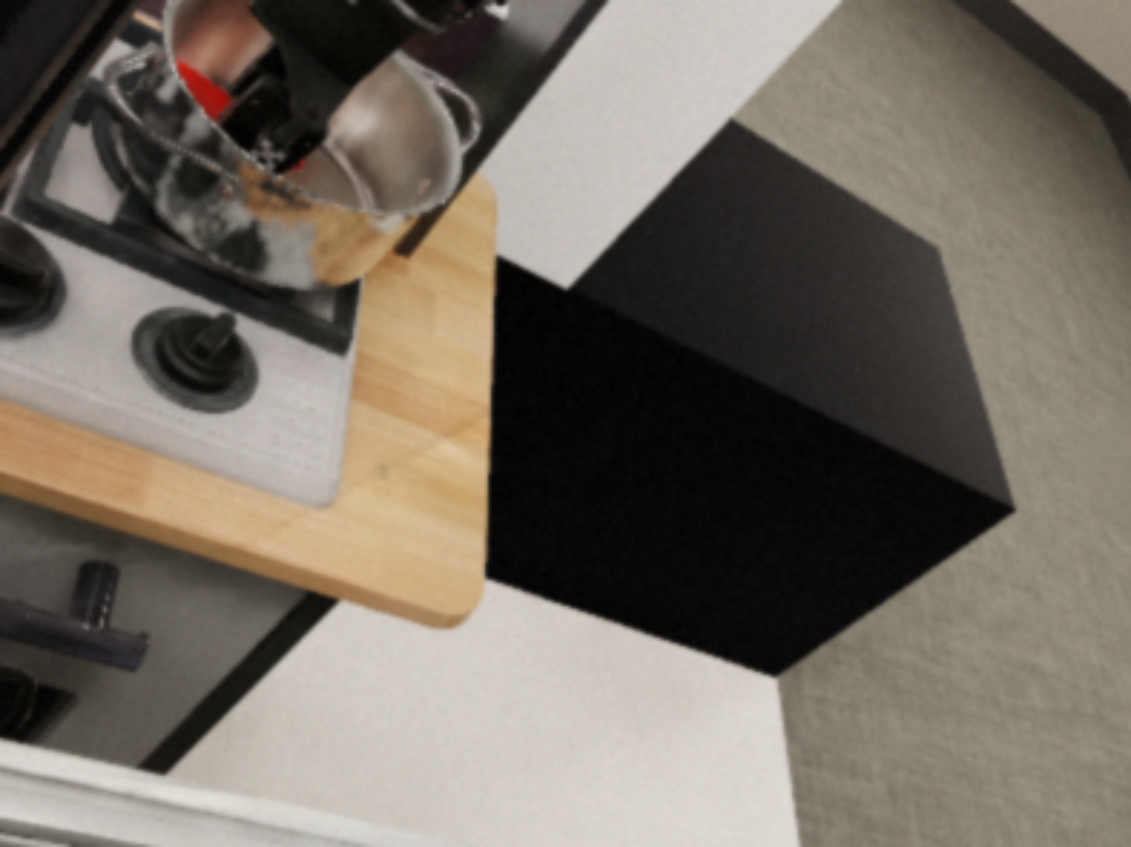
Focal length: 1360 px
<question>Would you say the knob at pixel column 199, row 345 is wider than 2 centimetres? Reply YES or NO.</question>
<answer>YES</answer>
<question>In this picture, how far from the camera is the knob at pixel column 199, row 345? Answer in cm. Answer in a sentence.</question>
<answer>Relative to the camera, the knob at pixel column 199, row 345 sits at a depth of 51.4 centimetres.</answer>
